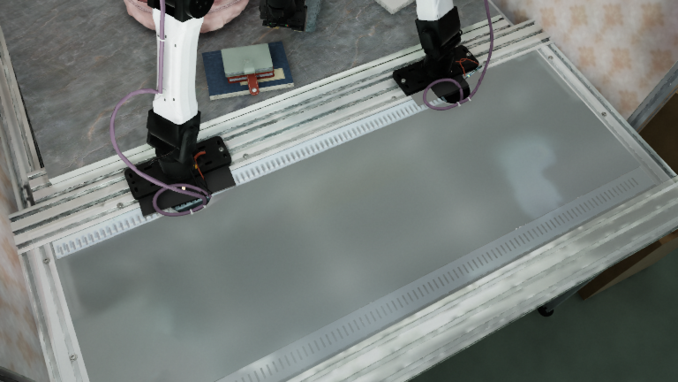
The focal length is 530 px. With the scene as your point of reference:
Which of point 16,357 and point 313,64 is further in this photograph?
point 313,64

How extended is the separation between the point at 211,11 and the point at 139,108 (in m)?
0.280

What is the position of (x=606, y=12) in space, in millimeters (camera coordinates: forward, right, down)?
(1135, 570, -379)

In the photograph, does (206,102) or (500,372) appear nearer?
(206,102)

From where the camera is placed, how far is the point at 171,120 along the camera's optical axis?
0.922 meters

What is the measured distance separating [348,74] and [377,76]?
71 mm

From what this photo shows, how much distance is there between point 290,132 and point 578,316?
1226mm

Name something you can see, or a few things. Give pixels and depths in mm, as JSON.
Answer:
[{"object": "green wallet", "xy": [234, 66], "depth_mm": 1141}]

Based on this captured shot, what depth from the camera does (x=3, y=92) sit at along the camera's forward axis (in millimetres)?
1194

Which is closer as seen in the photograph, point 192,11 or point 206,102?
point 192,11

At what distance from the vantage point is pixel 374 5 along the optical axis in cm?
132.2

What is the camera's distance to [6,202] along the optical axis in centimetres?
101.6

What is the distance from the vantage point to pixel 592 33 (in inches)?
46.76

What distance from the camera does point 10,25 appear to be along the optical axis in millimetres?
1226

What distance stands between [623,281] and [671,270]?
0.189m

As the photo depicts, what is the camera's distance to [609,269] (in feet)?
5.298

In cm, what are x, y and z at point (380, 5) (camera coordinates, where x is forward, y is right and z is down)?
(132.3, 10.2, -45.9)

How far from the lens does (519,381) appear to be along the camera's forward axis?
1.649 metres
